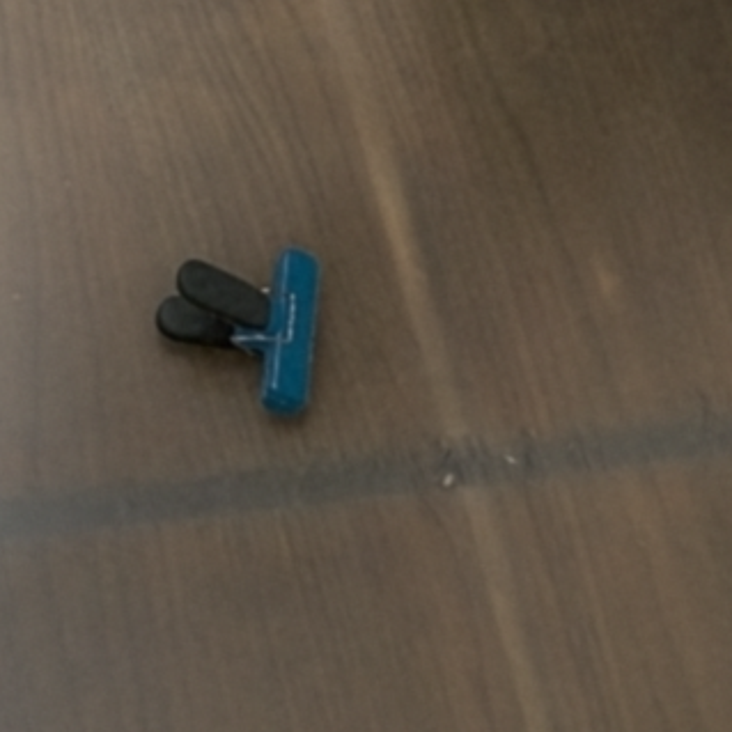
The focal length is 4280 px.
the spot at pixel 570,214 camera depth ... 1.8 m
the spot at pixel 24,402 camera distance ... 1.7 m
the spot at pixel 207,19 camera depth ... 1.9 m
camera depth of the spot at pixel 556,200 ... 1.8 m
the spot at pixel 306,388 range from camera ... 1.7 m
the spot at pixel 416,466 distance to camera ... 1.7 m
